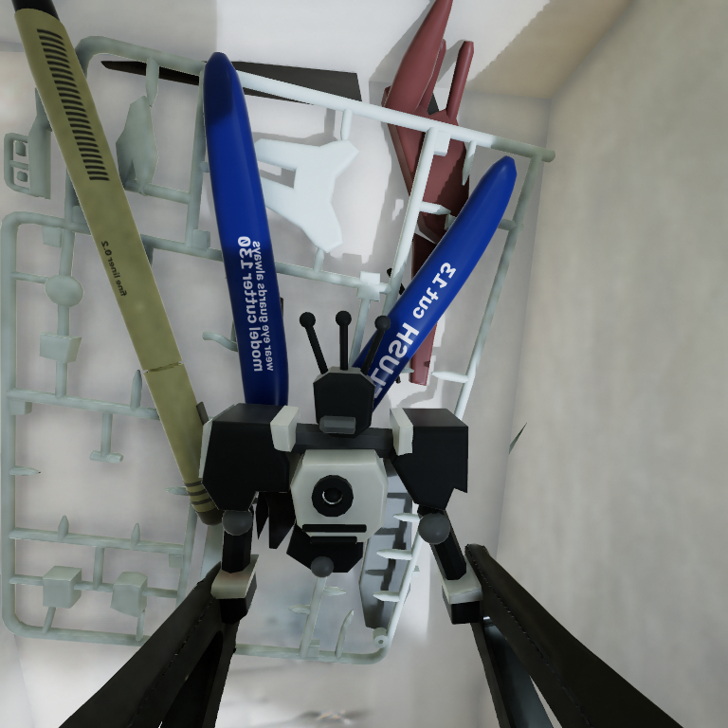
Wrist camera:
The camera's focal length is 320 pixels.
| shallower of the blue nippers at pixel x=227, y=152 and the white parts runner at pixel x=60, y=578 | The blue nippers |
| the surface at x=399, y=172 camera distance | 100 millimeters |
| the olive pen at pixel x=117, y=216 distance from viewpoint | 76 millimeters |
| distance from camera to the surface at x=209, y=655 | 73 millimeters |
